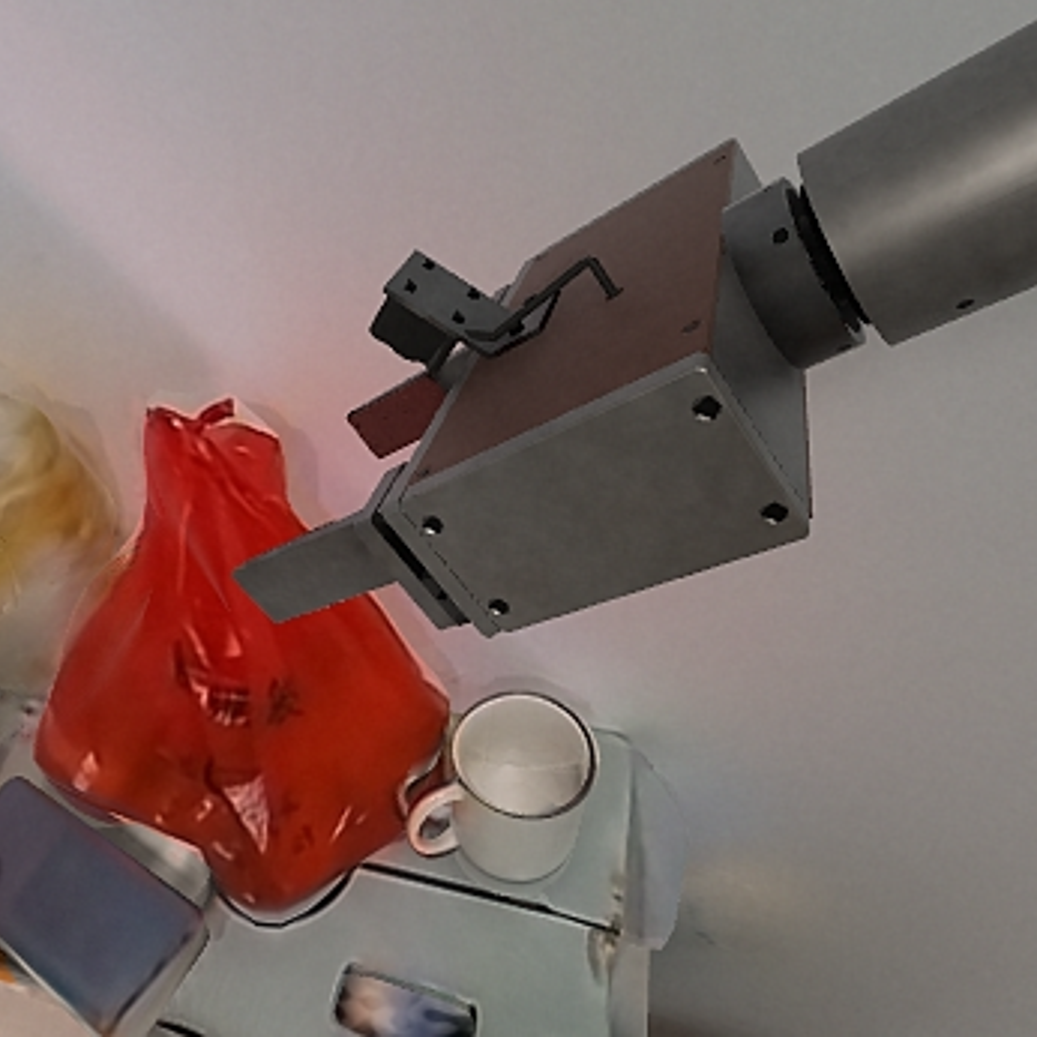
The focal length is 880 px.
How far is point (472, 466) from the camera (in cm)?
18.9
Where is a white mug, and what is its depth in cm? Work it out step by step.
Position in the image: (511, 831)
Opposite edges: (467, 876), (556, 698)
Size in pixels = sqrt((556 - 467)^2 + (876 - 698)^2) = 199 px
Real size: about 13.0 cm
Distance = focal length * real size / size in pixels = 880 * 13.0 / 199 = 57.5 cm
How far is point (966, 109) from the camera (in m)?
0.178
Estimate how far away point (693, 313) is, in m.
0.181
